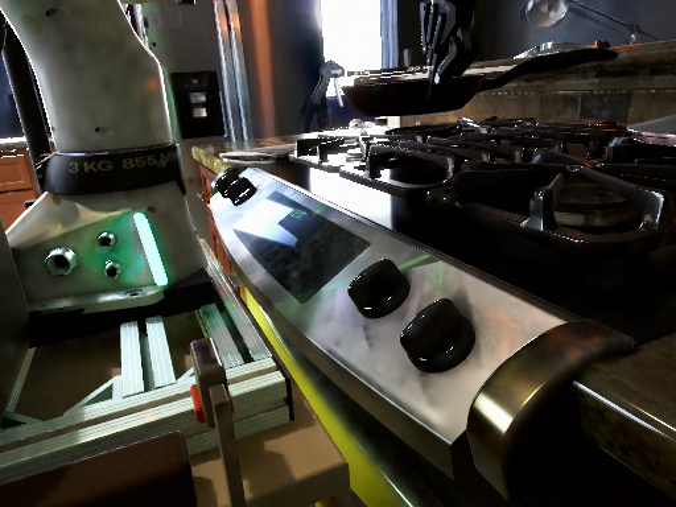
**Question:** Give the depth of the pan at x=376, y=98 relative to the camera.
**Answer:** 61 centimeters.

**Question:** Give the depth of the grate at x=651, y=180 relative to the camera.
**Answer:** 49 centimeters.

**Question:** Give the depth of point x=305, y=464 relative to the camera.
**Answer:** 32 centimeters.

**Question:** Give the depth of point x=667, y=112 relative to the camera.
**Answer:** 77 centimeters.

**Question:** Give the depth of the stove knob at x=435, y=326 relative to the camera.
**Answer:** 30 centimeters.

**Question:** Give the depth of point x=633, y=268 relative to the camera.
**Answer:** 34 centimeters.

